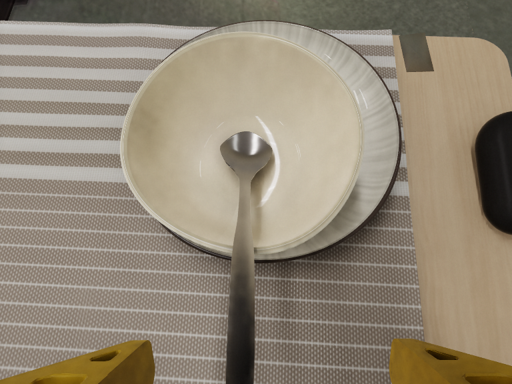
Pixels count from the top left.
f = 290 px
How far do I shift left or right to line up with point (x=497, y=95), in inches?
right by 7.4

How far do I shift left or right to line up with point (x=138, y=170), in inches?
left by 2.6

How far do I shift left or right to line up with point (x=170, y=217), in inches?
left by 1.9

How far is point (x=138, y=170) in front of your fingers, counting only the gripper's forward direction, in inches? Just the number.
2.9

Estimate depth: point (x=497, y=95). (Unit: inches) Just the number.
9.3

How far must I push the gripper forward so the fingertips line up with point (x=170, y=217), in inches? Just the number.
2.5

